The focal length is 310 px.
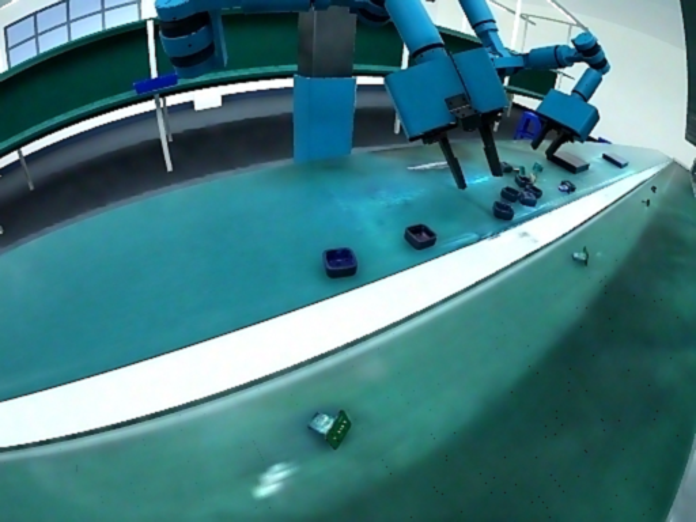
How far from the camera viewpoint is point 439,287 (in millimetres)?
289

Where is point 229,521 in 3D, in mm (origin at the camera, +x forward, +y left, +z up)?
(129, 73, -160)

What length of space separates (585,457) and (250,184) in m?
0.52

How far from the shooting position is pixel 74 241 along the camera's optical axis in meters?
0.32

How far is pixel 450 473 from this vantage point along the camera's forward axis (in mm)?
162

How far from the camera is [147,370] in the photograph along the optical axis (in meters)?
0.20

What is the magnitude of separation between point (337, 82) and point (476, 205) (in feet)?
1.74

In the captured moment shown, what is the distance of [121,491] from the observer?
12.5 centimetres

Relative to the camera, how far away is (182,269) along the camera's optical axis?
29.1 centimetres

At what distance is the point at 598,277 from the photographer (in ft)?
1.08

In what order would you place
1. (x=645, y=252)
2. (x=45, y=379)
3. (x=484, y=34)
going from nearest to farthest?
1. (x=45, y=379)
2. (x=645, y=252)
3. (x=484, y=34)

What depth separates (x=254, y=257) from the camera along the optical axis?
31.3 cm

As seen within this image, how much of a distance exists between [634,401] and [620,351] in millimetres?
65

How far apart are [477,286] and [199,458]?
0.30 m

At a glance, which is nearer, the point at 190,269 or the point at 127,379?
the point at 127,379

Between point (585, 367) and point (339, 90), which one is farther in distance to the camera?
point (339, 90)

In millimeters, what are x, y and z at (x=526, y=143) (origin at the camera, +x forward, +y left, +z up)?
(814, -573, 377)
